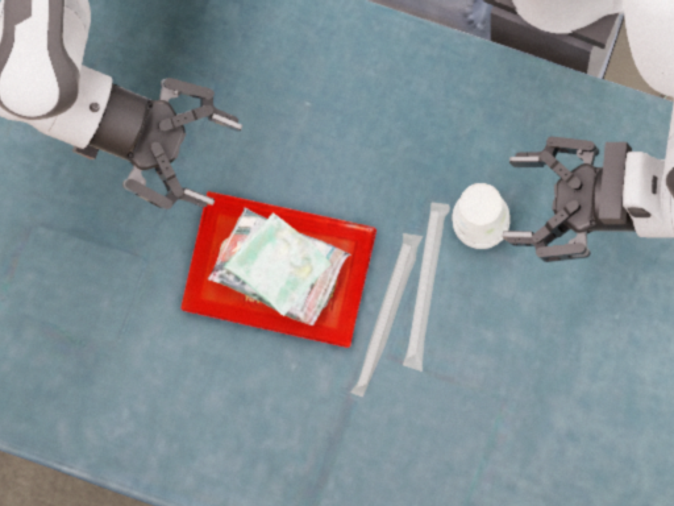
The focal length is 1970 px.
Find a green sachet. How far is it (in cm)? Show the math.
Pixel: (279, 260)
Edges: (250, 238), (306, 289)
Size in pixels = √((306 - 250)² + (289 - 238)²) = 76 px
Real size ≈ 9.7 cm
Distance from the camera = focal length × real size / size in pixels = 1970 × 9.7 / 76 = 251.4 cm
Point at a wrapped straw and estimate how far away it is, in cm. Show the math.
Pixel: (427, 276)
Edges: (412, 368), (440, 202)
Size in pixels = √((440 - 412)² + (368 - 202)²) = 168 px
Real size ≈ 21.5 cm
Distance from the camera = focal length × real size / size in pixels = 1970 × 21.5 / 168 = 252.1 cm
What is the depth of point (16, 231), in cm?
254.2
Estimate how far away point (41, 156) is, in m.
2.56
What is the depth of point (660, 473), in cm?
243.3
